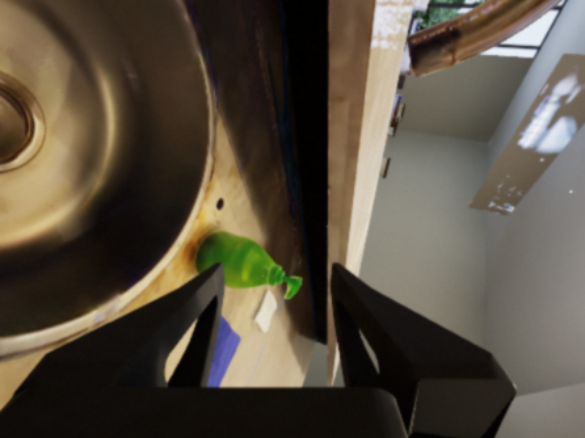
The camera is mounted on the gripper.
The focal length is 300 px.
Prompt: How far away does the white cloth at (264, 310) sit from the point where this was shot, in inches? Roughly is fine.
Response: 34

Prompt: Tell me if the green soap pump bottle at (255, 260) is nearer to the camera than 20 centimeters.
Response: No

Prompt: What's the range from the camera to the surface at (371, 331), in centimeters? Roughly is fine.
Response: 8

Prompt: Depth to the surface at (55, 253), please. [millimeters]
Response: 385

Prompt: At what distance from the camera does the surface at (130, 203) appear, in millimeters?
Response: 450

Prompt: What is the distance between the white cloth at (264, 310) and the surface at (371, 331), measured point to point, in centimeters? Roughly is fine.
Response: 82

